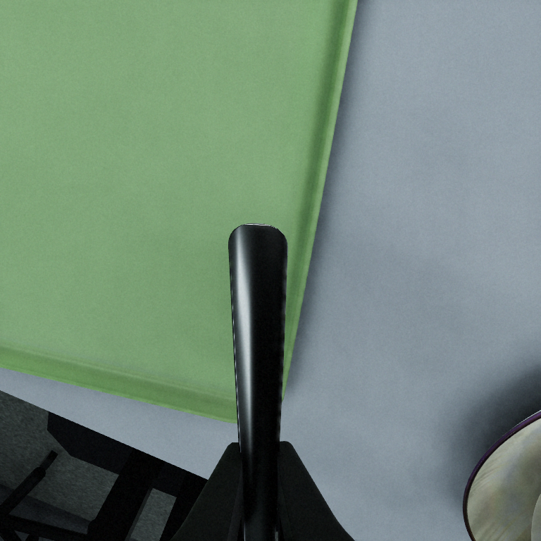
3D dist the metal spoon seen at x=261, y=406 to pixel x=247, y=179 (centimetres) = 13.3
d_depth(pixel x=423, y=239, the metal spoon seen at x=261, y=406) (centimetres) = 11.4
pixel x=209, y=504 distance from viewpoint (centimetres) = 7.5
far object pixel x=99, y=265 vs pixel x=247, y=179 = pixel x=99, y=265
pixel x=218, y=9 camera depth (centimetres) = 17.1
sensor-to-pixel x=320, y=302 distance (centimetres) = 23.1
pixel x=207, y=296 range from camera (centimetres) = 24.0
